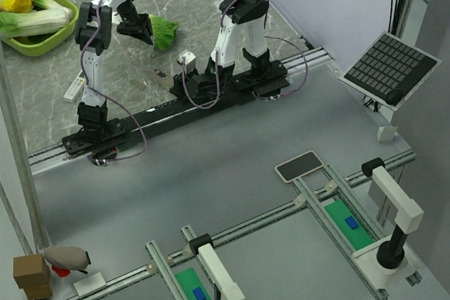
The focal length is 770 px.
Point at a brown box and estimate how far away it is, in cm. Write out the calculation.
Position in the image: (36, 280)
Edge pixels: (16, 282), (90, 260)
Apparent span = sqrt((90 - 16)**2 + (282 - 260)**2) = 77 px
Actual span ~ 20.1 cm
Distance = focal length * actual span / apparent span = 770 * 20.1 / 77 = 201.0 cm
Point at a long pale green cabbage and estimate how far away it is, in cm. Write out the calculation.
Position in the image: (51, 20)
Edge pixels: (31, 12), (32, 35)
Apparent span = sqrt((32 - 31)**2 + (35 - 12)**2) = 23 px
Actual span ~ 8.2 cm
Distance = focal length * actual span / apparent span = 770 * 8.2 / 23 = 274.5 cm
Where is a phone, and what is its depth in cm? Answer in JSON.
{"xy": [303, 165], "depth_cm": 243.6}
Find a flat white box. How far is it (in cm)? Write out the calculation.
Position in the image: (87, 285)
Edge pixels: (76, 291), (104, 279)
Apparent span = sqrt((104 - 76)**2 + (291 - 279)**2) = 30 px
Actual span ~ 8.3 cm
Distance = focal length * actual span / apparent span = 770 * 8.3 / 30 = 213.0 cm
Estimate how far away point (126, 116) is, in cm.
257.7
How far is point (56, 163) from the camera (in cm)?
243.9
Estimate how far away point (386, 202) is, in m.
2.73
